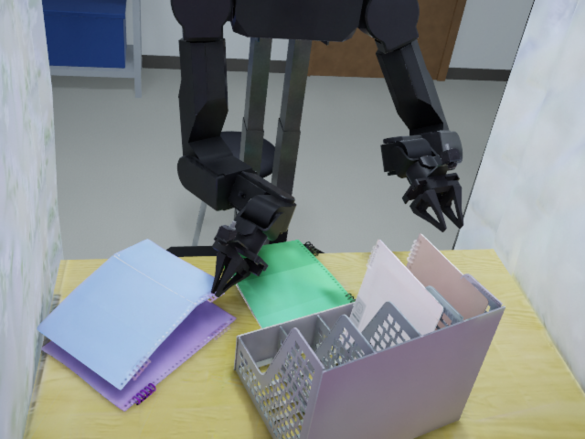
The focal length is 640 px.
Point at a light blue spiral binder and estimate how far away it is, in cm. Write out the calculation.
Location: (131, 302)
Edge pixels: (79, 360), (180, 258)
Size in the image = √((180 − 79)² + (360 − 258)²) = 144 px
Actual size ≈ 28.0 cm
Distance from the camera = focal length × actual size ÷ size in the image = 640 × 28.0 ÷ 144 = 124.4 cm
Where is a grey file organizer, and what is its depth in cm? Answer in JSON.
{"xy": [357, 392], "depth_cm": 91.4}
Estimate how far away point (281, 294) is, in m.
1.34
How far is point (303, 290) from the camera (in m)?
1.36
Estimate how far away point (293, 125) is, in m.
1.62
